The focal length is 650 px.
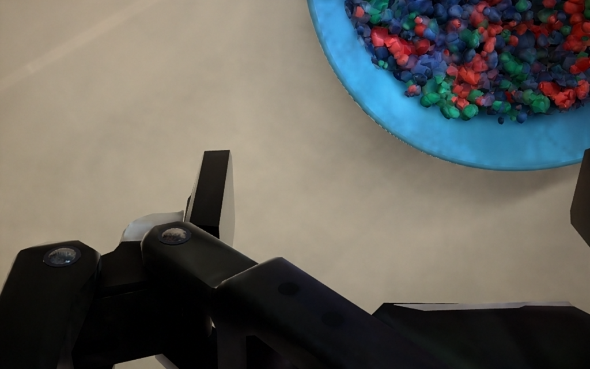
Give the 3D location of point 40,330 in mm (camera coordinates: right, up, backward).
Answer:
(-36, -21, -92)

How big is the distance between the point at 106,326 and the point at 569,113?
23.3 centimetres

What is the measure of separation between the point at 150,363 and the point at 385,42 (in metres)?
0.250

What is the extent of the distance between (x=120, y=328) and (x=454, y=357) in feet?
0.185

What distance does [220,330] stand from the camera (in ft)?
0.328

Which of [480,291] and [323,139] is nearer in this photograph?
[323,139]

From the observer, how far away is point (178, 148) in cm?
33.7

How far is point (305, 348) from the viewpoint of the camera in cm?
8.4

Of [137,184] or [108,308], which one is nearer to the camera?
[108,308]

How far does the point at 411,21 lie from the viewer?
0.273 meters

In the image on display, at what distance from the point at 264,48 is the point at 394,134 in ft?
0.289

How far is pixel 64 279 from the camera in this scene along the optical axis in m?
0.103

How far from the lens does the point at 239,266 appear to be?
10.5 centimetres

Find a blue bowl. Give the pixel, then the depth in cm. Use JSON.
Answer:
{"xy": [562, 149], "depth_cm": 27.1}

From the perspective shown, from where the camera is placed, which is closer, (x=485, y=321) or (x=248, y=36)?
(x=485, y=321)

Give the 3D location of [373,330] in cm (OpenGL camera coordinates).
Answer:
(1.0, -1.9, -8.6)

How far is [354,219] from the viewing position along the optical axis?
1.170 feet

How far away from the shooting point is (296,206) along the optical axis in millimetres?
353
